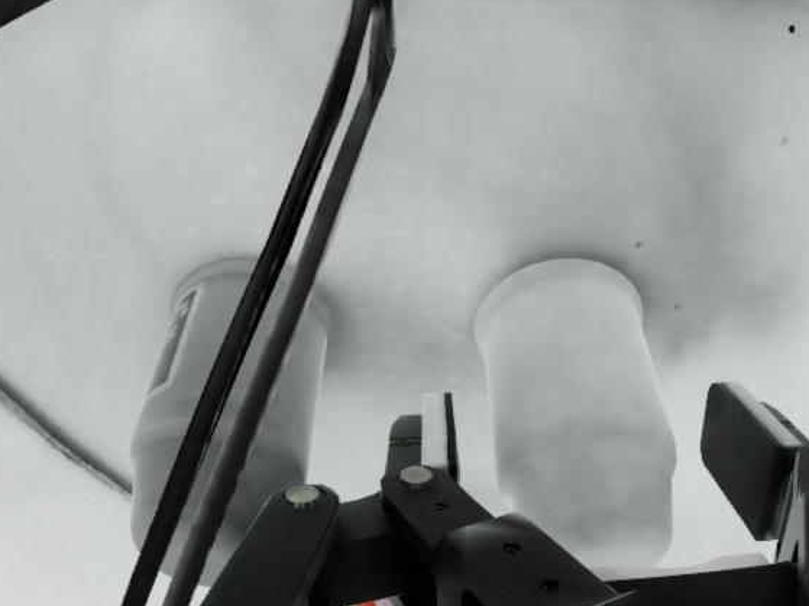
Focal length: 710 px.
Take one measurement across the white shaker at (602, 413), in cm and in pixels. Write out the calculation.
True size ≈ 3.8 cm
Endpoints: (492, 430), (664, 404)
Size in pixels = sqrt((664 - 492)^2 + (430 - 404)^2) = 174 px
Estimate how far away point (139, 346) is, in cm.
19.1
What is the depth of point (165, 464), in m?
0.130
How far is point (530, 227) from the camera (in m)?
0.163
